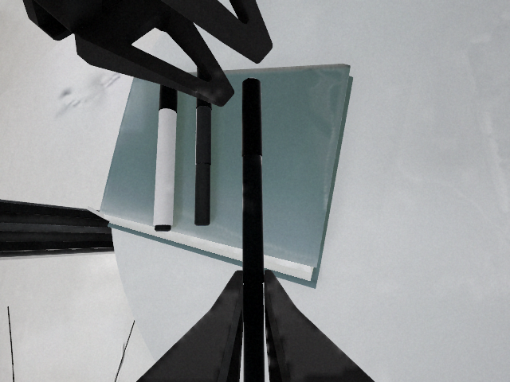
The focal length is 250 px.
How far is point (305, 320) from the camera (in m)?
0.07
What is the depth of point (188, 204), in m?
0.21
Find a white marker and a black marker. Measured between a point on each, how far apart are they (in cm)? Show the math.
White marker: at (170, 131), depth ≈ 21.6 cm
Black marker: at (252, 354), depth ≈ 10.0 cm
Difference across the image ≈ 13.7 cm
Depth difference = 21.6 - 10.0 = 11.6 cm
Distance = √(difference across the image² + depth difference²) = √(13.7² + 11.6²) = 18.0 cm
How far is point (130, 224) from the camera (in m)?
0.23
